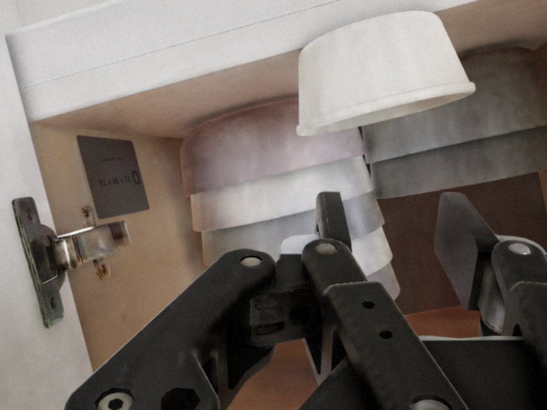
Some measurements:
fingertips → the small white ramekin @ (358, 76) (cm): 8.9
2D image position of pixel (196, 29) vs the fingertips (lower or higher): higher
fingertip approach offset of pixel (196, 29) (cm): 13.5
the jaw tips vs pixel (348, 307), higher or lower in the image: higher
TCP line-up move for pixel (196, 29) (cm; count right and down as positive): -7.9, -4.7
